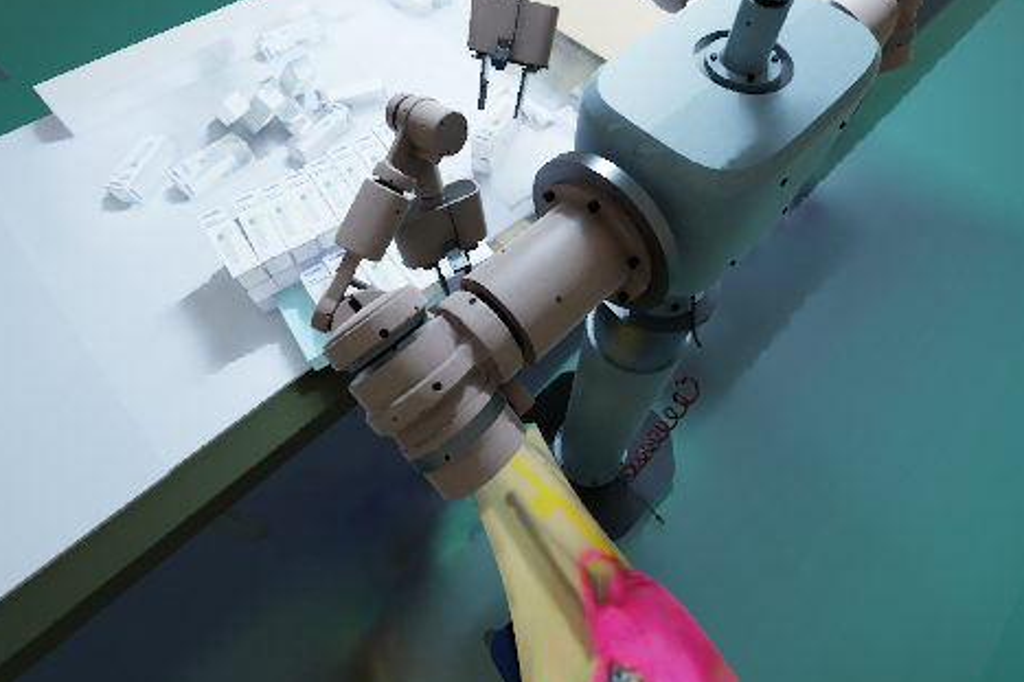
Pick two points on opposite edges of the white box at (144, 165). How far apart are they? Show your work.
Real span ≈ 16.0 cm
Endpoints: (119, 199), (166, 137)
Apparent span = √((166 - 119)² + (199 - 137)²) = 78 px
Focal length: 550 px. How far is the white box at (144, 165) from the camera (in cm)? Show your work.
Depth = focal length · real span / apparent span = 550 · 16.0 / 78 = 112.8 cm
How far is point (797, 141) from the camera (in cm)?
45.1
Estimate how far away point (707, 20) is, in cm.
52.7
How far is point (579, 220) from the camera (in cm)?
46.3
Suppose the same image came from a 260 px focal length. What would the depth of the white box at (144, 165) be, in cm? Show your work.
Depth = focal length · real span / apparent span = 260 · 16.0 / 78 = 53.3 cm
